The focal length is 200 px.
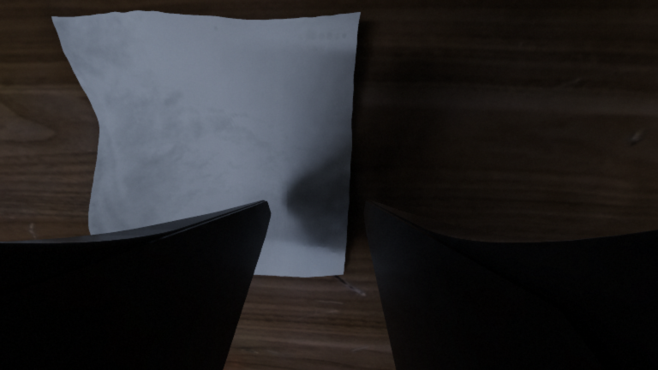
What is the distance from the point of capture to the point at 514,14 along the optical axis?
10.1 centimetres

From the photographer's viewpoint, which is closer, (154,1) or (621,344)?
(621,344)

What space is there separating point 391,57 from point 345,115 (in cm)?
3.8

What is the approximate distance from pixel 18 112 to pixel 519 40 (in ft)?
0.96

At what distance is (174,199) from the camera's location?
0.408 ft

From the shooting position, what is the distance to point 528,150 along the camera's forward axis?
0.12 metres

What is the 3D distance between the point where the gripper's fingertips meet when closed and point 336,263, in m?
0.04

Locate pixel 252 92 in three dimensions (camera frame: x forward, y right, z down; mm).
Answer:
(112, -42, -51)

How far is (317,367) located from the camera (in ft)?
0.53

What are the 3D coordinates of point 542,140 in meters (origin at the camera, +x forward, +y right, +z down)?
(0.114, 0.120, -0.025)

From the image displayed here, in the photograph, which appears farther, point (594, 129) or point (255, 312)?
point (255, 312)

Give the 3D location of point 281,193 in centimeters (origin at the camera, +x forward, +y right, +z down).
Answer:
(12.5, -2.9, 0.5)

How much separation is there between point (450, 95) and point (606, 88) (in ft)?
0.26

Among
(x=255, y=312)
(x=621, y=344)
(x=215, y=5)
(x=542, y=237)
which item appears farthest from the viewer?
(x=255, y=312)

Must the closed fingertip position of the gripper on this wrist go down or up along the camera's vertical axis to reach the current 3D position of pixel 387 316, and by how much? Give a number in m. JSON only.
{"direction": "down", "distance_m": 0.037}

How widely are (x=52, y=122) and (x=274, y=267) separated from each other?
0.542ft

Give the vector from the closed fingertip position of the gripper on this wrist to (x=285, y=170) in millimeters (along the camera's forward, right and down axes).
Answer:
(11, -19, -21)

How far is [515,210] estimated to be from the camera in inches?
4.89

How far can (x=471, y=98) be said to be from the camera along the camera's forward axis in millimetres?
111

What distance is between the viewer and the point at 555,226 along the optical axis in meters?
0.12

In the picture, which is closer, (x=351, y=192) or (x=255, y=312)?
(x=351, y=192)

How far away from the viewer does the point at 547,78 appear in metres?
0.11

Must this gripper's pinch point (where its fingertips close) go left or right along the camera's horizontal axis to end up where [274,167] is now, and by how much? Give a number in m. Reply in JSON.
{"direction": "left", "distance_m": 0.026}

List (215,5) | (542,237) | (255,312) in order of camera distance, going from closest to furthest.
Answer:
(215,5)
(542,237)
(255,312)

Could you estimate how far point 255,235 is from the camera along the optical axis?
0.09 metres

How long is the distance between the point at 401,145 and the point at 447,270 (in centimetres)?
9.2

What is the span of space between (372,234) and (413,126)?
67 mm
